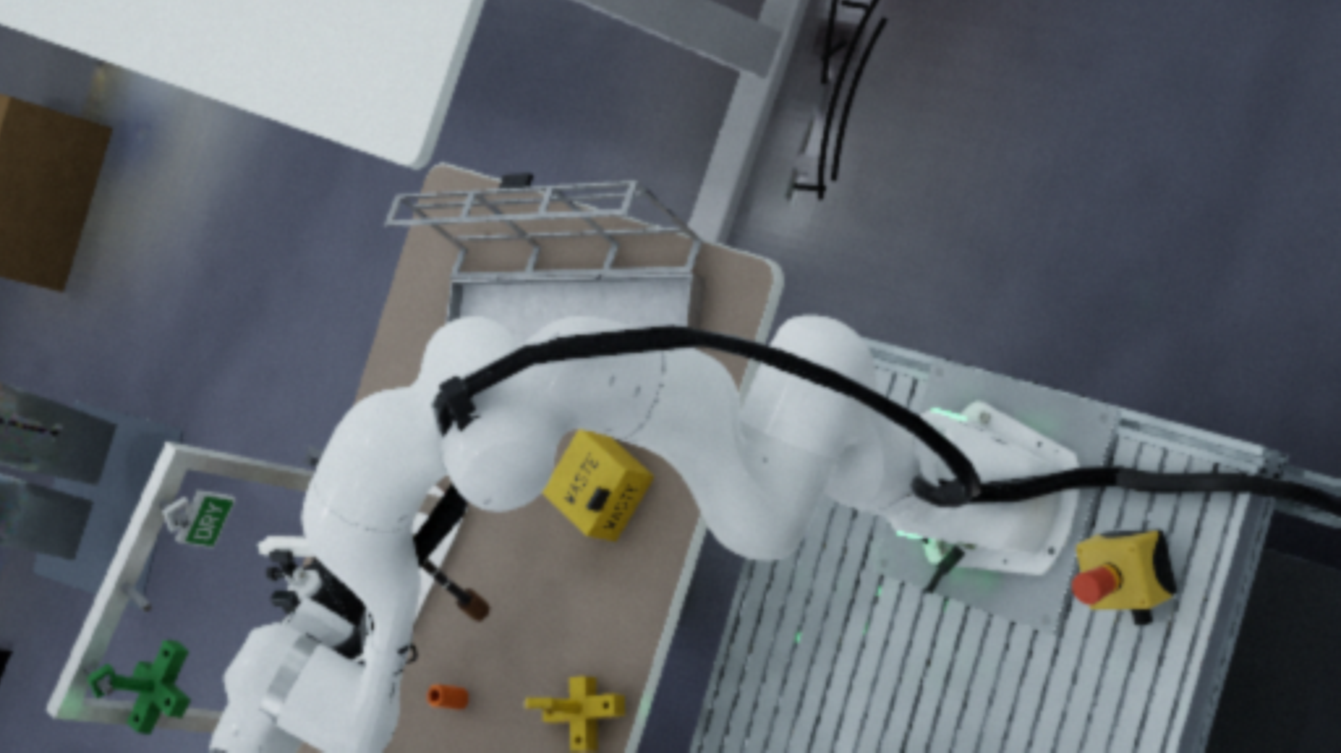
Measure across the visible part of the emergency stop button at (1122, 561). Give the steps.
Actual size ~ 8.0 cm
Edge pixels: (1121, 531), (1125, 609)
Size in pixels = sqrt((1125 - 1121)**2 + (609 - 531)**2) = 78 px
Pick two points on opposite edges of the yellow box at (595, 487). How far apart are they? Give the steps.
Actual size ~ 10.4 cm
Edge pixels: (575, 523), (619, 447)
Size in pixels = sqrt((619 - 575)**2 + (523 - 447)**2) = 88 px
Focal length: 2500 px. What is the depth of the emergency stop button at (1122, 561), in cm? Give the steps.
Depth = focal length * actual size / size in pixels = 2500 * 8.0 / 78 = 256.4 cm
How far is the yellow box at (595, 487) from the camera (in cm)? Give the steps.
Depth = focal length * actual size / size in pixels = 2500 * 10.4 / 88 = 295.5 cm
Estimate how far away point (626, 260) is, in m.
3.012
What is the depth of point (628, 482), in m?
2.885
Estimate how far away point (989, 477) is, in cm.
267.1
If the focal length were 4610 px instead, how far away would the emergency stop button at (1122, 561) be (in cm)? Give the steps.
Depth = focal length * actual size / size in pixels = 4610 * 8.0 / 78 = 472.8 cm
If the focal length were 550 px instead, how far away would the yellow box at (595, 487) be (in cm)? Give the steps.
Depth = focal length * actual size / size in pixels = 550 * 10.4 / 88 = 65.0 cm
